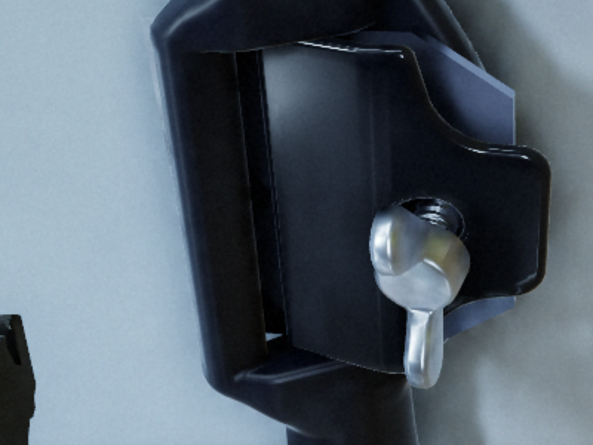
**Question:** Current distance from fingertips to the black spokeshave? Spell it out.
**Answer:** Thirty-three millimetres

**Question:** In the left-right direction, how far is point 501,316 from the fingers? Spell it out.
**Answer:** Right by sixteen millimetres

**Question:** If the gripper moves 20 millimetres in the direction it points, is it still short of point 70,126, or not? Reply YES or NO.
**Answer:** YES

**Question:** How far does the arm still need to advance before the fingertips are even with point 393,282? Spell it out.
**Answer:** Seventeen millimetres

